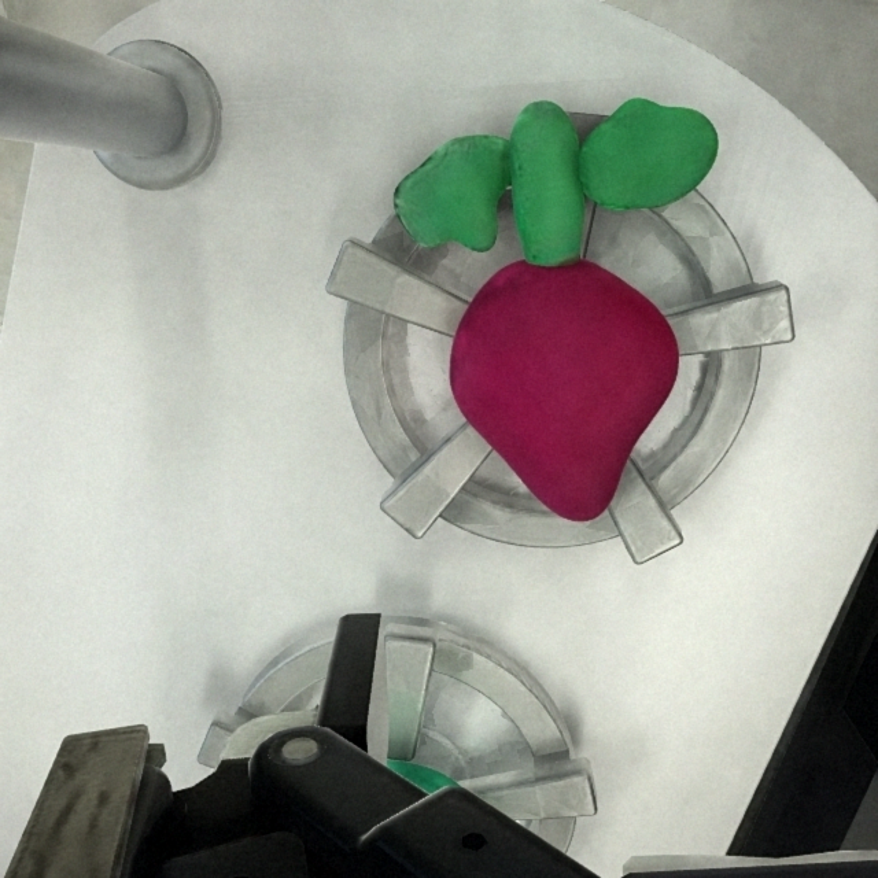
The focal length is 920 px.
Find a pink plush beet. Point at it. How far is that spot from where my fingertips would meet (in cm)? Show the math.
Where the fingertips would meet: at (621, 618), depth ≈ 16.7 cm
Pink plush beet: at (597, 347), depth ≈ 23.8 cm
Ahead = object depth - fingertip depth = 23.8 - 16.7 = 7.1 cm
Right of the fingertips ≈ 0.8 cm
Down from the fingertips ≈ -5.6 cm
Total distance = √(ahead² + right² + down²) = √(7.1² + 0.8² + (-5.6)²) = 9.1 cm
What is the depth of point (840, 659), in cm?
76.9
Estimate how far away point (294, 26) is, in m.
0.281
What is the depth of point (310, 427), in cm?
31.3
